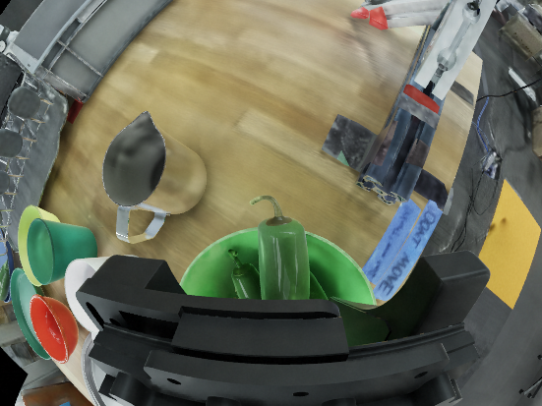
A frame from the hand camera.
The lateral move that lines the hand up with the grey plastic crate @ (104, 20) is 27.0 centimeters to the left.
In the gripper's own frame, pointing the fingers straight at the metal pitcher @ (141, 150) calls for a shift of 14.7 centimeters to the left and 9.0 centimeters up.
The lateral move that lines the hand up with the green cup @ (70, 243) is 24.4 centimeters to the left.
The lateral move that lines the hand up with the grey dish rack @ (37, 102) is 34.1 centimeters to the left.
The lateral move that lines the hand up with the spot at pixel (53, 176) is 38.3 centimeters to the left.
